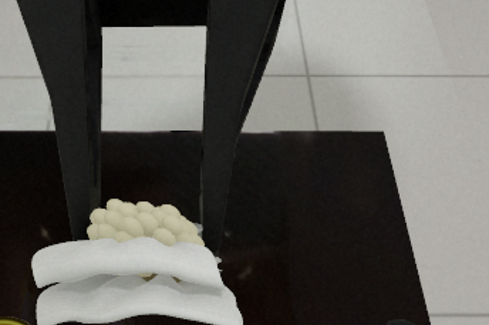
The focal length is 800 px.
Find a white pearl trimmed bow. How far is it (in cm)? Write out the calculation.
Position in the image: (130, 263)
Endpoints: (31, 263), (217, 265)
Size in pixels = √((217 - 31)² + (265 - 263)²) = 186 px
Real size ≈ 3.4 cm
Distance from the camera = focal length × real size / size in pixels = 800 × 3.4 / 186 = 14.6 cm
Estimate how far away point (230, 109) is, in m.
0.174
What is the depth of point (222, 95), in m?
0.174
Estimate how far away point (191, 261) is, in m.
0.143
